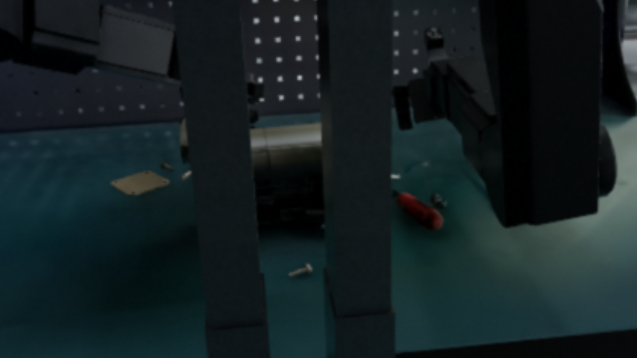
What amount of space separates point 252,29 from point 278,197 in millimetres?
508

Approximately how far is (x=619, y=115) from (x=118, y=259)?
0.938 meters

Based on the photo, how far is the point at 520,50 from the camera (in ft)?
2.000

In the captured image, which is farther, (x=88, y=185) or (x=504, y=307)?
(x=88, y=185)

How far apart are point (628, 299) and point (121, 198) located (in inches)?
27.39

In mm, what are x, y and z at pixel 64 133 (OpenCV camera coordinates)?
(-467, -83, 1358)

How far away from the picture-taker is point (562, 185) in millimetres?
668

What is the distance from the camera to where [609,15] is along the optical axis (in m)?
1.410

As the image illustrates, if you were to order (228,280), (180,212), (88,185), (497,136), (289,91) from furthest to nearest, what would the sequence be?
1. (289,91)
2. (88,185)
3. (180,212)
4. (497,136)
5. (228,280)

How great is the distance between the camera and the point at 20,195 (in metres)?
1.102

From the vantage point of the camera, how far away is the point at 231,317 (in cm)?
53.1

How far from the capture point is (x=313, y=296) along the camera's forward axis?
2.668 feet

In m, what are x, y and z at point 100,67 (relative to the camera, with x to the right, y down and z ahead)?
(-0.266, -0.136, 0.901)

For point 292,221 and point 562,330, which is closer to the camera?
point 562,330

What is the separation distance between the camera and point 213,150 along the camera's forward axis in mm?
480

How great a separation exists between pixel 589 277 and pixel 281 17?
0.760m

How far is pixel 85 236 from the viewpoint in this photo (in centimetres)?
97.1
